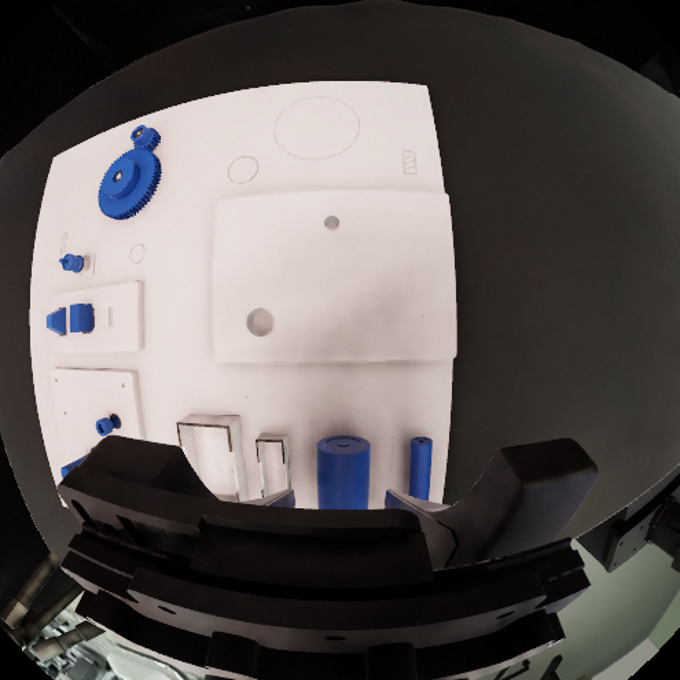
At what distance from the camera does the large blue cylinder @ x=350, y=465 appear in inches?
around 6.3 inches
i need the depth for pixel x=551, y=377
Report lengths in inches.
around 7.7 inches
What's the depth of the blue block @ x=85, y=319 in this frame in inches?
around 6.9 inches
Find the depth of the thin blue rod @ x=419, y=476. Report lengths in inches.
around 7.1 inches
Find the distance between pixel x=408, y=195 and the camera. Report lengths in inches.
around 6.8 inches
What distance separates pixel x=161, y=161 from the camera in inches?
around 7.3 inches
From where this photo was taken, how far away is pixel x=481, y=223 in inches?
around 7.6 inches
